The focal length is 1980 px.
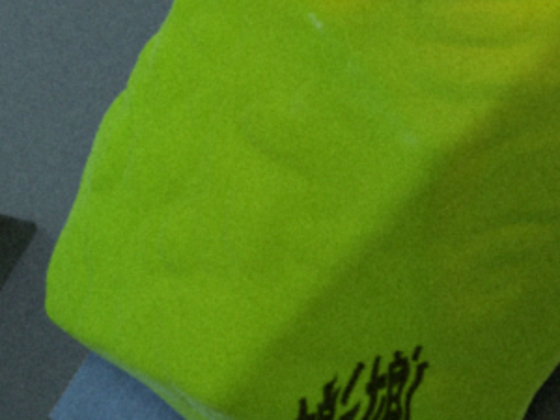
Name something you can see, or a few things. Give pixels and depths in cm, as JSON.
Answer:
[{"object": "yellow-green plastic bag", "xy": [404, 96], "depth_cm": 110.6}]

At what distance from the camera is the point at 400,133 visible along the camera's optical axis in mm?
1101

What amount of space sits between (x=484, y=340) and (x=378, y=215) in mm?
131

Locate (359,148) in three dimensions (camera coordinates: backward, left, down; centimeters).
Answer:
(-111.8, -4.5, -3.5)

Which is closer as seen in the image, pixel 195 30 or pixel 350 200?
pixel 350 200

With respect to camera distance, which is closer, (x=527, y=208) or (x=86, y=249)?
(x=527, y=208)

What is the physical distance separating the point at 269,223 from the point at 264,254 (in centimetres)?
2.0

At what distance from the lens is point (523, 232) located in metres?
1.163

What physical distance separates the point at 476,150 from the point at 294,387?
0.193 metres

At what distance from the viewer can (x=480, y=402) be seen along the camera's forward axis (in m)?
1.231

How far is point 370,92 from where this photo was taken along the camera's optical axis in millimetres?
1111

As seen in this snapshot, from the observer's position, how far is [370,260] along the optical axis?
3.725ft

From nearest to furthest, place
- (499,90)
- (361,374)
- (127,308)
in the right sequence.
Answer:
(499,90), (361,374), (127,308)

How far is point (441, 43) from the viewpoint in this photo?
111.1 centimetres

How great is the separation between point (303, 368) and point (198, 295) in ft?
0.267

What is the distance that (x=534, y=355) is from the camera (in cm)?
124.1

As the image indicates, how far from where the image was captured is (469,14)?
3.636ft

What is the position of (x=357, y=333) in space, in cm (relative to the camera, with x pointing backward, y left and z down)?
(-116.9, -4.6, 7.3)
